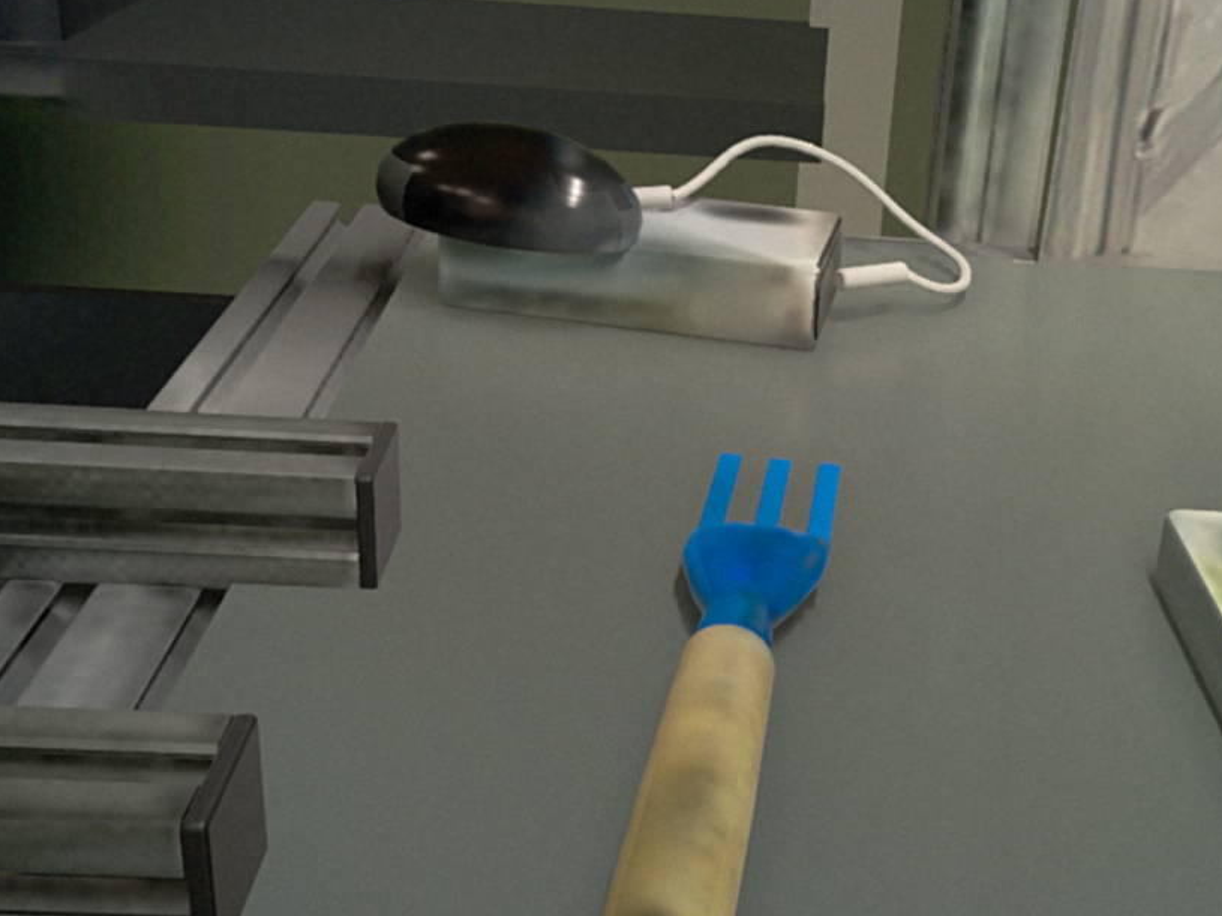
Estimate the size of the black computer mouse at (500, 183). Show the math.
Physical span ≈ 8.5 cm
Opposite edges: (379, 164), (641, 207)
Apparent span = √((641 − 379)² + (207 − 164)²) = 266 px
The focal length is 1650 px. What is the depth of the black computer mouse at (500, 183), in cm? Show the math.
Depth = focal length × physical span / apparent span = 1650 × 8.5 / 266 = 52.7 cm
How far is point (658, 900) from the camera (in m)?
0.249
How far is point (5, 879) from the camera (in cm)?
25.9
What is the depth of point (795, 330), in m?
0.505
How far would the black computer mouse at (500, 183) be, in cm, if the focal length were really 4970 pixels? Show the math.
Depth = focal length × physical span / apparent span = 4970 × 8.5 / 266 = 158.8 cm
